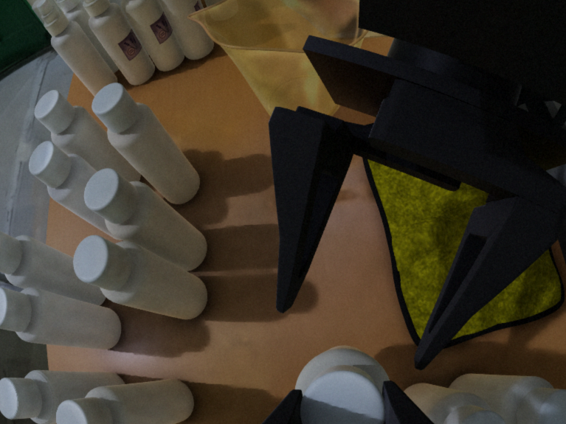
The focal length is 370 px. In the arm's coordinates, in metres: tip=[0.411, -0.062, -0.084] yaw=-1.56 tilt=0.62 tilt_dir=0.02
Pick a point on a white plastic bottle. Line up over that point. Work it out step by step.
White plastic bottle: at (142, 411)
Spot straight below the gripper: (342, 396)
Gap right in the picture ≈ -0.121 m
Gap up in the picture ≈ -0.028 m
Picture right, in the arm's axes = (cos(yaw), sin(yaw)) = (cos(-1.56), sin(-1.56)) = (0.011, -1.000)
Picture up, in the arm's axes = (-sin(yaw), cos(yaw)) = (1.000, 0.011)
Move = gap right · picture right + gap up · picture up = -0.121 · (0.011, -1.000) + (-0.028) · (1.000, 0.011) = (-0.029, 0.121) m
Goal = tip + move = (0.411, -0.062) + (-0.029, 0.121) = (0.382, 0.059) m
Length of the move = √((-0.029)² + 0.121²) = 0.124 m
Already lined up (within 0.02 m)? 0.124 ≥ 0.02, so no
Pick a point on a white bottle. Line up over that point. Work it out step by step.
White bottle: at (5, 310)
Spot straight below the gripper: (342, 396)
Gap right in the picture ≈ -0.199 m
Gap up in the picture ≈ 0.023 m
Picture right, in the arm's axes = (cos(yaw), sin(yaw)) = (cos(-1.56), sin(-1.56)) = (0.011, -1.000)
Picture up, in the arm's axes = (-sin(yaw), cos(yaw)) = (1.000, 0.011)
Move = gap right · picture right + gap up · picture up = -0.199 · (0.011, -1.000) + 0.023 · (1.000, 0.011) = (0.021, 0.199) m
Goal = tip + move = (0.411, -0.062) + (0.021, 0.199) = (0.432, 0.137) m
Length of the move = √(0.021² + 0.199²) = 0.200 m
Already lined up (within 0.02 m)? 0.200 ≥ 0.02, so no
